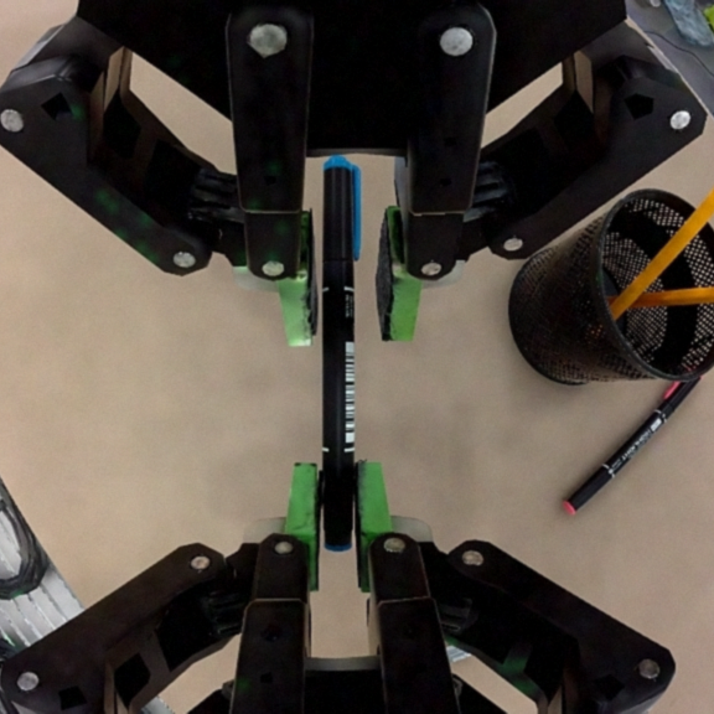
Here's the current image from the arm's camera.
Q: Do you know how far the fingertips are from the yellow pencil at (655, 269)?
A: around 6.8 inches
Q: Compute the depth of the black mesh pen holder at (536, 306) in camera coordinates.
A: around 8.7 inches
Q: lateral/vertical alignment correction for the black mesh pen holder at (536, 306)
A: right by 3.9 inches; up by 1.7 inches
Q: how far ahead of the gripper tips is the yellow writing utensil at (679, 298) along its axis
A: around 2.0 inches
